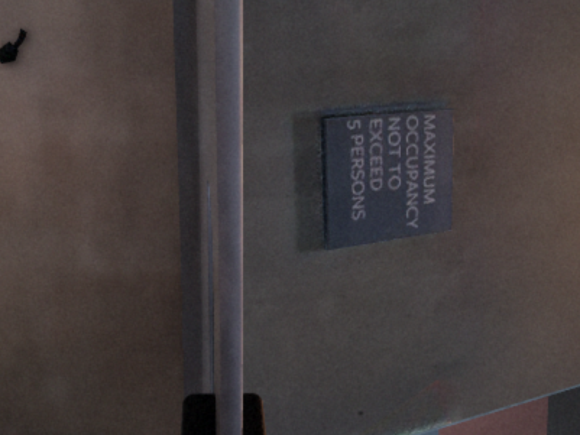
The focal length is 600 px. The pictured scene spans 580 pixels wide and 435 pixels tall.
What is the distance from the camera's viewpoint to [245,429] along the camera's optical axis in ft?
0.40

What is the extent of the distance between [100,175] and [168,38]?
0.06 metres

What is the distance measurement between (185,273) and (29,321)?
77mm

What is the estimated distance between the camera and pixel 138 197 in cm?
24.9

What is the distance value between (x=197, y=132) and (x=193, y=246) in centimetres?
5.2

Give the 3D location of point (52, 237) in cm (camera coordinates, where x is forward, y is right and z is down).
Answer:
(25.2, -10.4, 0.9)

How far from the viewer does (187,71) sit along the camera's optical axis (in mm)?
230

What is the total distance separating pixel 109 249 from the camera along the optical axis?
0.839 ft

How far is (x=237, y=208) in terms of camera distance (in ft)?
0.30

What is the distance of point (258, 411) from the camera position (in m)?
0.13

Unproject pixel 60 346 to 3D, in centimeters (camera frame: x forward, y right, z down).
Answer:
(27.1, -10.8, 6.1)

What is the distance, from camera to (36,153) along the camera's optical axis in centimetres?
23.8

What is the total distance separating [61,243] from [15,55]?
82mm

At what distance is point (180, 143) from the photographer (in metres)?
0.24

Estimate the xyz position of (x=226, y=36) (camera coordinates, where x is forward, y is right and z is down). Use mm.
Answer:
(83, -9, -25)

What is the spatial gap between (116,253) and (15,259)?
0.05m

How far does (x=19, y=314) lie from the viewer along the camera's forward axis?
10.37 inches

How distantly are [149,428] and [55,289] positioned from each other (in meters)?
0.09
